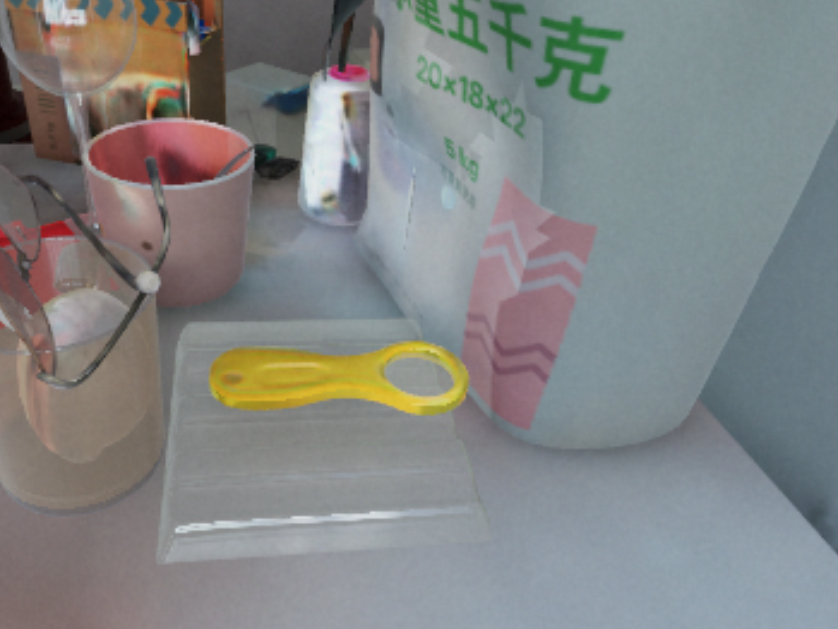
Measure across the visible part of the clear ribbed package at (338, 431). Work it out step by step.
Real span ≈ 13.5 cm
Endpoints: (168, 443), (453, 424)
Apparent span = sqrt((453 - 168)^2 + (443 - 424)^2) = 286 px
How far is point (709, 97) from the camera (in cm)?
25.4
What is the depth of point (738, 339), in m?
0.413
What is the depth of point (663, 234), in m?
0.283
